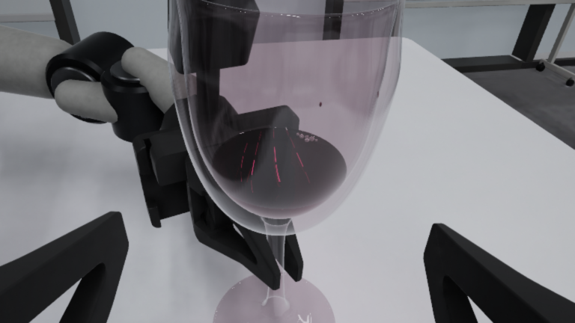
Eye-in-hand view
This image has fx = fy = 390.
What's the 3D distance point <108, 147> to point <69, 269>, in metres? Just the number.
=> 0.462
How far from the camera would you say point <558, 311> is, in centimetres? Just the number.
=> 6.9
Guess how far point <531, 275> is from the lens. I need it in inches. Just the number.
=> 14.3
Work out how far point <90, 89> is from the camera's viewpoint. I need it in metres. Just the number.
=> 0.300
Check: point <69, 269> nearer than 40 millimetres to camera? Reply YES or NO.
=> NO
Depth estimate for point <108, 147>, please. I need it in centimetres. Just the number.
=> 51.0
